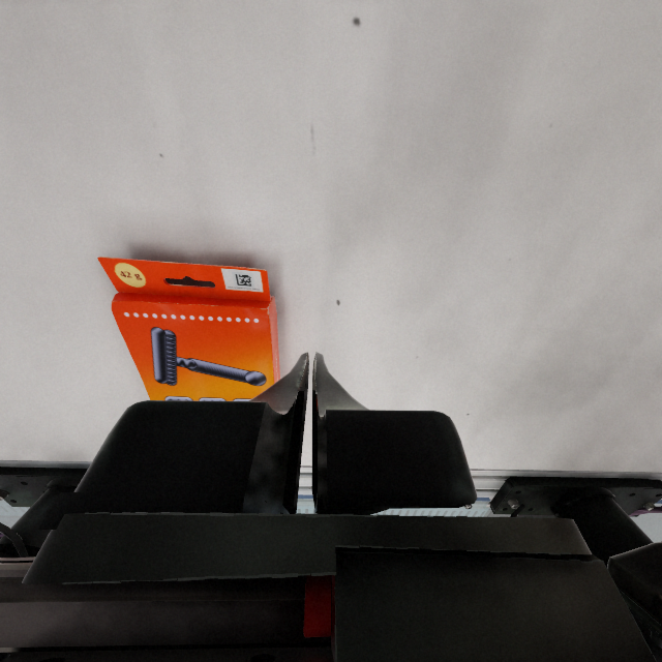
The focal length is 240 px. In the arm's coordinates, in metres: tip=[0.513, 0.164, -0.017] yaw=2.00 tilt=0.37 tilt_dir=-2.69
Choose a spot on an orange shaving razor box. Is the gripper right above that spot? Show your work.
Orange shaving razor box: at (189, 354)
Going straight down, the gripper lands at: (313, 316)
Error right in the image: about -0.086 m
Error up in the image: about -0.022 m
Image right, in the arm's axes = (cos(yaw), sin(yaw)) = (cos(2.00), sin(2.00)) = (-0.416, 0.909)
Image up, in the arm's axes = (-sin(yaw), cos(yaw)) = (-0.909, -0.416)
Move = error right * image right + error up * image up = -0.086 * (-0.416, 0.909) + (-0.022) * (-0.909, -0.416) = (0.056, -0.069) m
New position = tip + move = (0.513, 0.164) + (0.056, -0.069) = (0.569, 0.095) m
Distance to move = sqrt(0.056^2 + (-0.069)^2) = 0.089 m
Lined up (within 0.02 m)? 0.089 >= 0.02, so no
